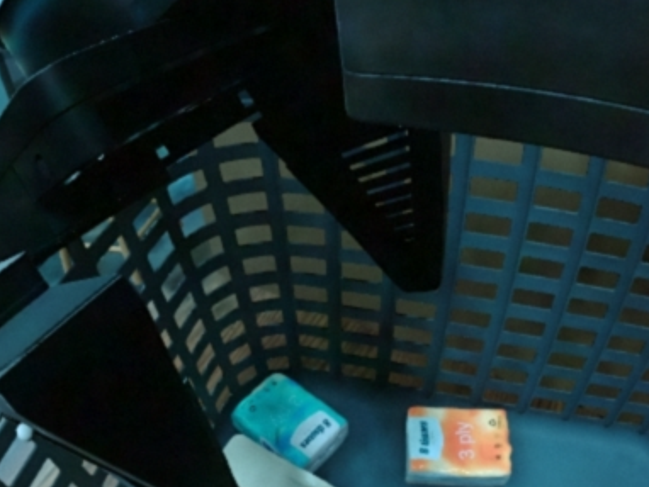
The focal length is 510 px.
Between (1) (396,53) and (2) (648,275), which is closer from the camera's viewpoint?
(1) (396,53)

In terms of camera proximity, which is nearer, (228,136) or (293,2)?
(293,2)

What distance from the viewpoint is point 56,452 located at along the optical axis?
0.190 meters

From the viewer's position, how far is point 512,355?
0.404m

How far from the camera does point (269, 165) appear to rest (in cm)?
28.9

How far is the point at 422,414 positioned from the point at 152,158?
28.1 centimetres

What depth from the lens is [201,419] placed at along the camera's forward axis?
70mm

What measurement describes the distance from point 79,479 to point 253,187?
0.620 feet

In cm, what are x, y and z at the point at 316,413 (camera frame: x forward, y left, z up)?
(34.0, 0.4, -11.7)

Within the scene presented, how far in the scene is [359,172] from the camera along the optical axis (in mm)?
157

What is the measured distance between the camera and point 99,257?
222 mm

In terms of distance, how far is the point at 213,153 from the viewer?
0.283 metres

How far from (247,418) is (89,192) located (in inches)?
10.69

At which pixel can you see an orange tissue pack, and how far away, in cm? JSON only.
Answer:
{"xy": [457, 448], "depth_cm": 31.3}

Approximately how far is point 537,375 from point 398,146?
24.2 centimetres

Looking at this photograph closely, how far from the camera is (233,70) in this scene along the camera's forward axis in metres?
0.085

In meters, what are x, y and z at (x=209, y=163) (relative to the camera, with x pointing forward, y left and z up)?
(0.285, 0.065, 0.047)

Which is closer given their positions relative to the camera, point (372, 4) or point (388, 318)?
point (372, 4)
